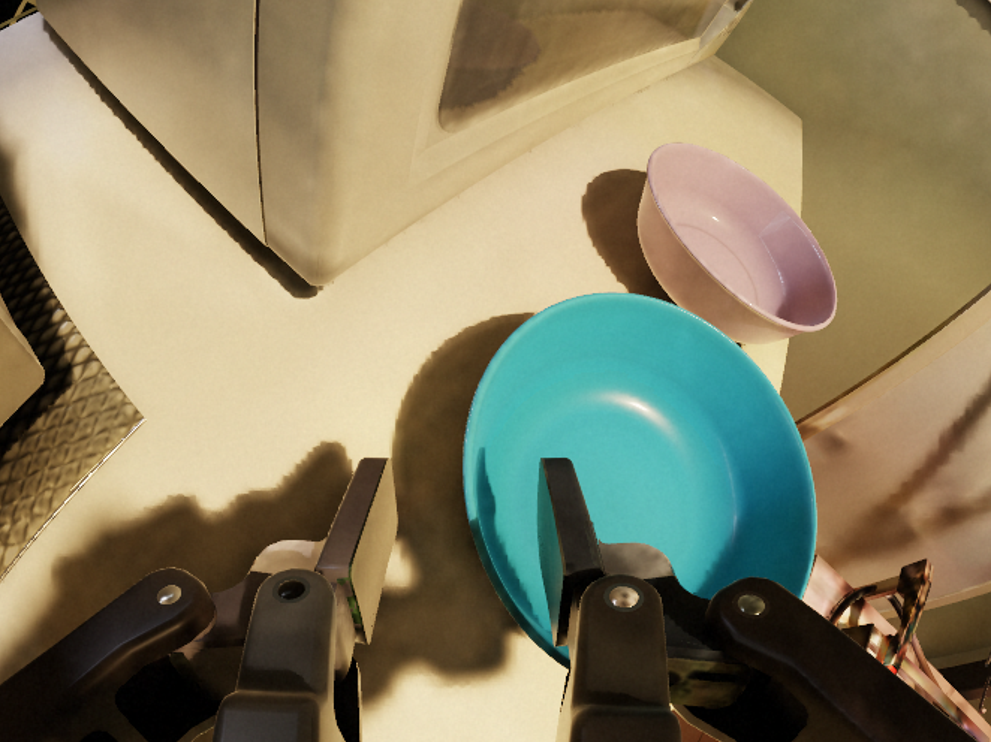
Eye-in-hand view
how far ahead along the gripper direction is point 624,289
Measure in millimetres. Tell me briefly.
About 115 mm, forward only.
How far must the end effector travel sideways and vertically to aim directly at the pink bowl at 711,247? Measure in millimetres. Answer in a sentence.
Translate 127 mm right and 39 mm up.
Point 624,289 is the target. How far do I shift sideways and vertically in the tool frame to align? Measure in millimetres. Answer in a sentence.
You'd move 66 mm right and 22 mm up.
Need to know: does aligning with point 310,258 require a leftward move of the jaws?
yep
